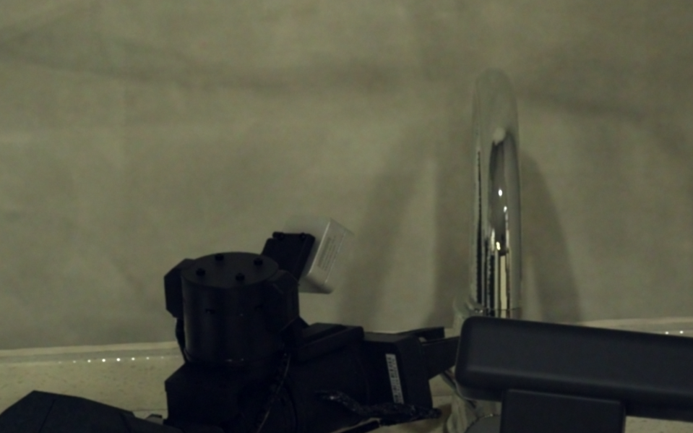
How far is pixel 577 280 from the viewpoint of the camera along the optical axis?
72.12 inches

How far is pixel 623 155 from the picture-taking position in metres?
1.776

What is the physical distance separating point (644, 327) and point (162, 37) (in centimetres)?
39.8

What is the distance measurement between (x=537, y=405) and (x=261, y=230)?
2.331ft

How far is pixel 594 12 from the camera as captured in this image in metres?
1.714

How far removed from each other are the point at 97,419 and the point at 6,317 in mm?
436

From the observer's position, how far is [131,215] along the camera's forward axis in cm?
178.3

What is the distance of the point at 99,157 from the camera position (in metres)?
1.756

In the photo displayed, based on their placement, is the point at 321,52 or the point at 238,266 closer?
the point at 238,266

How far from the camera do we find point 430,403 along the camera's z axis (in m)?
1.640

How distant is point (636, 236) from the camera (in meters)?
1.814

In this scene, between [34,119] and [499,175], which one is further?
[34,119]

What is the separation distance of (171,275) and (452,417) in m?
0.313

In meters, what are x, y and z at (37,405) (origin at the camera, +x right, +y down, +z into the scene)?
(-0.160, 0.098, 1.405)

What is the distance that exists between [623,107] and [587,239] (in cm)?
10.6

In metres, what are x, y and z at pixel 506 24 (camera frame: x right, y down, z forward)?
(0.102, -0.122, 1.715)

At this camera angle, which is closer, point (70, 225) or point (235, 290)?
point (235, 290)

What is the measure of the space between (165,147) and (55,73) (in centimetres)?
8.9

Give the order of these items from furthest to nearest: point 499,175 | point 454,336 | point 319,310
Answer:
point 319,310 → point 454,336 → point 499,175

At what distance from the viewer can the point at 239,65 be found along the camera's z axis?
67.78 inches

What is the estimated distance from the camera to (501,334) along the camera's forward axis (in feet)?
3.645

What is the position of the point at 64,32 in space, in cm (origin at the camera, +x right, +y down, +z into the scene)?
(-17.7, -11.5, 170.1)

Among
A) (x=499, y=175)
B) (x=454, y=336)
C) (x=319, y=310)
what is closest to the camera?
(x=499, y=175)
